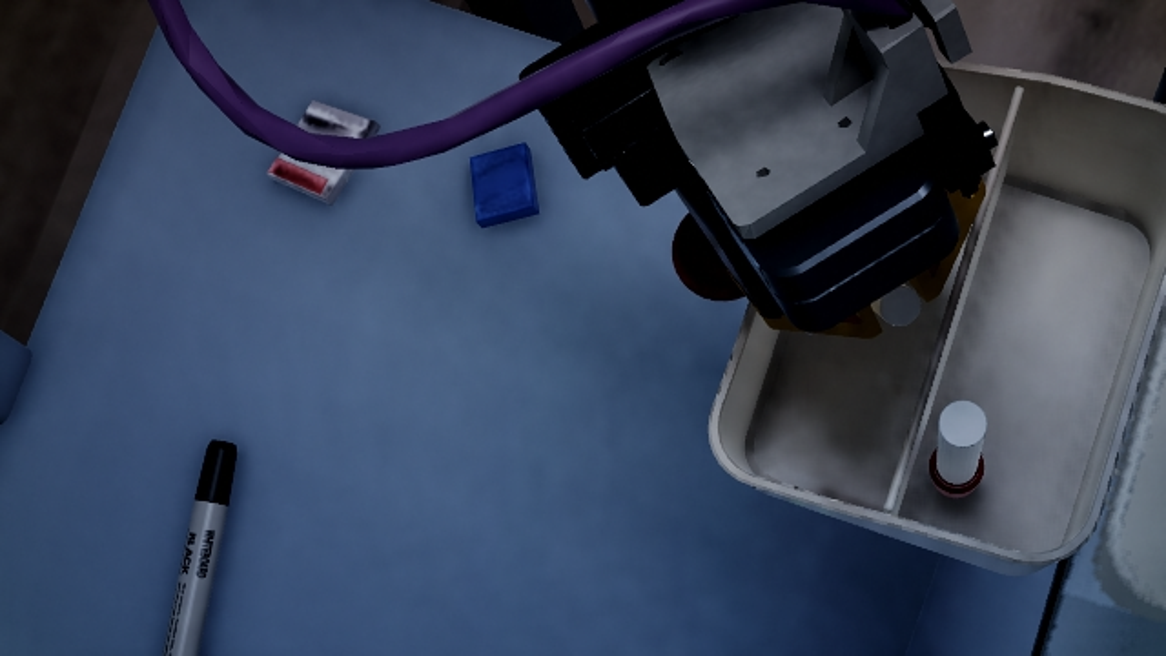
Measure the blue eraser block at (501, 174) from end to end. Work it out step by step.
True size ≈ 3.5 cm
Opposite edges: (498, 149), (508, 222)
Size in the image = √((508 - 498)² + (222 - 149)²) = 74 px
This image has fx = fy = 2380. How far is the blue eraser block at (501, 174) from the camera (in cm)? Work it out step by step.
Depth = focal length × true size / size in the image = 2380 × 3.5 / 74 = 112.6 cm
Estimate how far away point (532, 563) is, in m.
1.124
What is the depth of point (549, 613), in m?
1.119
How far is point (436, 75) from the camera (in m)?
1.175
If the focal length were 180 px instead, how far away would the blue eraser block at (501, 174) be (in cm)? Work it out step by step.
Depth = focal length × true size / size in the image = 180 × 3.5 / 74 = 8.5 cm
